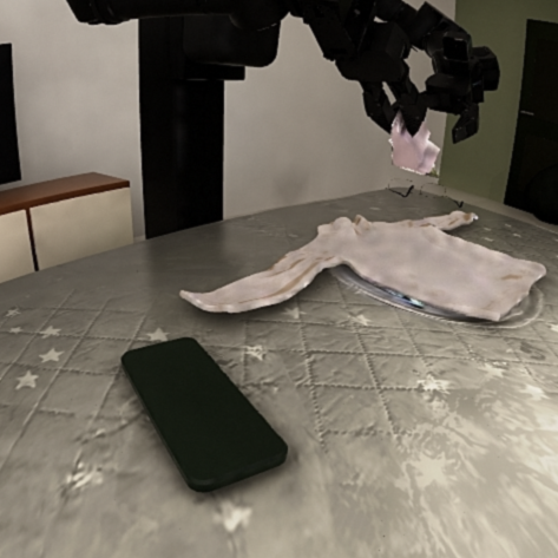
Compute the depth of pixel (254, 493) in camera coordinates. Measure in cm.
24.2 cm
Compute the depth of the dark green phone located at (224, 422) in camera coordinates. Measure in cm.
28.2 cm
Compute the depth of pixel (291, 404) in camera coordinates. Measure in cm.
32.3 cm
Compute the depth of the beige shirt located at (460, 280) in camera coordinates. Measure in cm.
57.4 cm
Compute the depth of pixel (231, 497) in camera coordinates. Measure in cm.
23.8 cm
